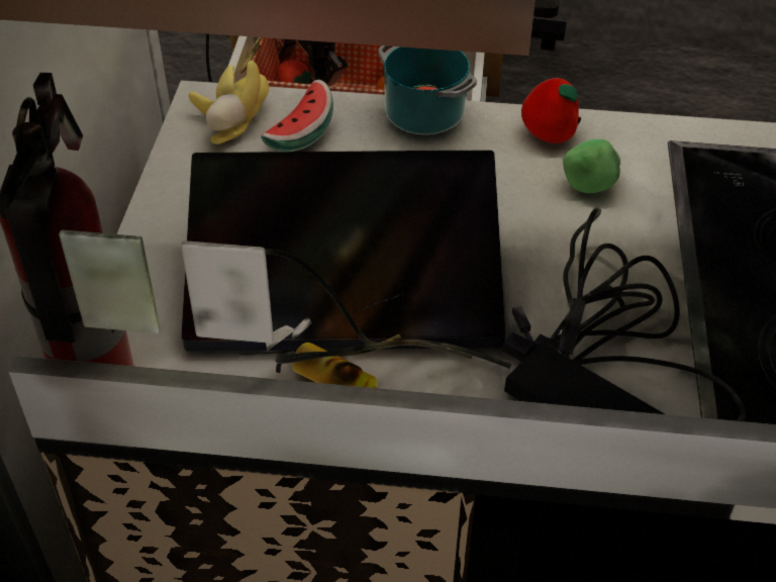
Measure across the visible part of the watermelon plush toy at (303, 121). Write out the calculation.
Physical size ≈ 5.1 cm
Endpoints: (292, 111), (319, 137)
Size in the image = √((319 − 292)² + (137 − 111)²) = 37 px
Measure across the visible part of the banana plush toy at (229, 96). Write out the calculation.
Physical size ≈ 6.7 cm
Endpoints: (219, 81), (248, 124)
Size in the image = √((248 − 219)² + (124 − 81)²) = 52 px
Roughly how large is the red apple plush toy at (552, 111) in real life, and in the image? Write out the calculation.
Physical size ≈ 7.9 cm
Endpoints: (532, 133), (575, 89)
Size in the image = √((575 − 532)² + (133 − 89)²) = 62 px
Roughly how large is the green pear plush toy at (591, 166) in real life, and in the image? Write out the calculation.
Physical size ≈ 7.4 cm
Endpoints: (566, 179), (618, 154)
Size in the image = √((618 − 566)² + (179 − 154)²) = 58 px
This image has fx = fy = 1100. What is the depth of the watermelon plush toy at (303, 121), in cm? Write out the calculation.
Depth = focal length × physical size ÷ size in the image = 1100 × 5.1 ÷ 37 = 151.6 cm
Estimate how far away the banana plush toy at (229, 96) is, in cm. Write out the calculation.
Depth = focal length × physical size ÷ size in the image = 1100 × 6.7 ÷ 52 = 141.7 cm
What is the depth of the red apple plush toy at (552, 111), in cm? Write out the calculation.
Depth = focal length × physical size ÷ size in the image = 1100 × 7.9 ÷ 62 = 140.2 cm
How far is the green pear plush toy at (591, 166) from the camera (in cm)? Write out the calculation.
Depth = focal length × physical size ÷ size in the image = 1100 × 7.4 ÷ 58 = 140.3 cm
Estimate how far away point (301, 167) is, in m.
1.273
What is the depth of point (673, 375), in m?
1.189
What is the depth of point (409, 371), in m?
1.190
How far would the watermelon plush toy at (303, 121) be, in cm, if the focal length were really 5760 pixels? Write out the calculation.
Depth = focal length × physical size ÷ size in the image = 5760 × 5.1 ÷ 37 = 793.9 cm
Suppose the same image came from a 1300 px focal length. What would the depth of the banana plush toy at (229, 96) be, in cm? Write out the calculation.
Depth = focal length × physical size ÷ size in the image = 1300 × 6.7 ÷ 52 = 167.5 cm
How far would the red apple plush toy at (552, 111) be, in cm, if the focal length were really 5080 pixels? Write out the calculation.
Depth = focal length × physical size ÷ size in the image = 5080 × 7.9 ÷ 62 = 647.3 cm
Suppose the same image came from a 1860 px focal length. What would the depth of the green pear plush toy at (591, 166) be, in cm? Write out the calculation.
Depth = focal length × physical size ÷ size in the image = 1860 × 7.4 ÷ 58 = 237.3 cm
